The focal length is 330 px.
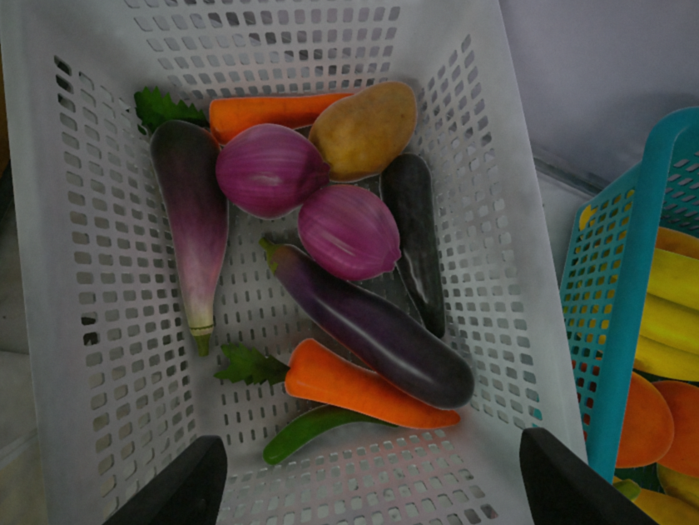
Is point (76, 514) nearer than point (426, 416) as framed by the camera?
Yes

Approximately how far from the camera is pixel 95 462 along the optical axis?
0.540 ft

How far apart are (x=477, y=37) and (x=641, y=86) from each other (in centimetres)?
13.5

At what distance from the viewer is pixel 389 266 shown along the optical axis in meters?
0.233

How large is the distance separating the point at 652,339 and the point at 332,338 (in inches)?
9.55

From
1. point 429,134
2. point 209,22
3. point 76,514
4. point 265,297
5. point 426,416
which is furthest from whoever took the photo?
point 429,134

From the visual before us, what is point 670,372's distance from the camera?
247 millimetres

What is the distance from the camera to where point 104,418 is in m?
0.202

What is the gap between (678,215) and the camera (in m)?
0.280

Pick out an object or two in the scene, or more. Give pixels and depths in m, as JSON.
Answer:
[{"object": "orange carrot", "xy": [343, 384], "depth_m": 0.228}, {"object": "white plastic basket", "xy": [95, 47], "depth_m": 0.205}, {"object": "purple onion", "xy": [329, 218], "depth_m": 0.211}, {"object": "dark purple eggplant", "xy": [402, 346], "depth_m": 0.222}, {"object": "brown potato", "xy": [360, 129], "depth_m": 0.229}, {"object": "teal plastic basket", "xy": [661, 147], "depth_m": 0.196}]

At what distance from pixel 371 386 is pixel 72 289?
0.182m

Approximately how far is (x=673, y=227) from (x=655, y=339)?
128 millimetres

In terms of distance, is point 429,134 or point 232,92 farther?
point 429,134

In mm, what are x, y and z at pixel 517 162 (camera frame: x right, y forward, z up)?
(96, 186, 57)

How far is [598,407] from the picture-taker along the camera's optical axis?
18.3 cm

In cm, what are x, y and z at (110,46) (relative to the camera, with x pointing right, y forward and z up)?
(-14.6, 21.0, 13.3)

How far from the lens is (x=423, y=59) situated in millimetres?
248

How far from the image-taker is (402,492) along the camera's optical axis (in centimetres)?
26.6
